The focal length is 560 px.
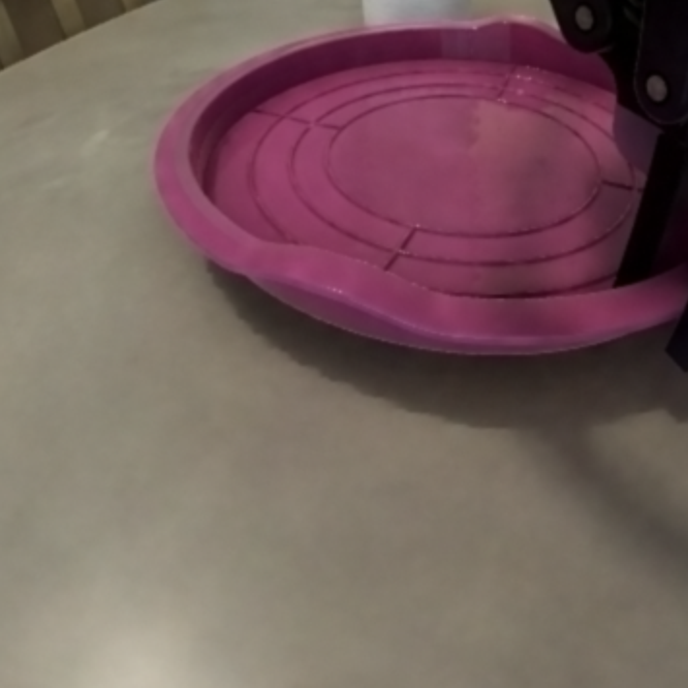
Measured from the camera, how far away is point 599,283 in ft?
0.379

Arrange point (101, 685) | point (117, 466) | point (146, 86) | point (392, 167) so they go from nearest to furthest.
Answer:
point (101, 685) < point (117, 466) < point (392, 167) < point (146, 86)

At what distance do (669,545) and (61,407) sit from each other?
12.7 centimetres

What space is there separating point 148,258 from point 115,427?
0.056 metres

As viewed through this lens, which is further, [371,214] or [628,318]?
[371,214]

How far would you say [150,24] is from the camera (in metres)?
0.316

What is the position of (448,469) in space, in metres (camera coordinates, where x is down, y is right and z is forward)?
(0.024, 0.020, 0.104)

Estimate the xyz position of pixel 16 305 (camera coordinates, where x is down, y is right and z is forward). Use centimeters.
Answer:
(-0.8, -8.9, 13.6)

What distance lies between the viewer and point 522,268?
0.400 ft

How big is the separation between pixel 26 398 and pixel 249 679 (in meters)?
0.080

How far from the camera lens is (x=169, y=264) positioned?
14.6cm

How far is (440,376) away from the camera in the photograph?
0.119 meters

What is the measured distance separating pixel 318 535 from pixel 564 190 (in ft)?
0.354

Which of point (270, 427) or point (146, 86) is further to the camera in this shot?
point (146, 86)

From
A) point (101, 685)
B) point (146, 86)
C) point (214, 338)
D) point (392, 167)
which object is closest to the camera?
point (101, 685)

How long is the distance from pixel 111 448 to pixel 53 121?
0.185 m

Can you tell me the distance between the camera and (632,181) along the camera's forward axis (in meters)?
0.143

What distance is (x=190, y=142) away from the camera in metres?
0.143

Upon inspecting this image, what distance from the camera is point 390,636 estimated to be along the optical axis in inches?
3.30

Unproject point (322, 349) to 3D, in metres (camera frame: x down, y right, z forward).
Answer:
(0.001, -0.005, 0.125)

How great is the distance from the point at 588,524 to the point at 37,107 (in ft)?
0.920

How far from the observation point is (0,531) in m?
0.093
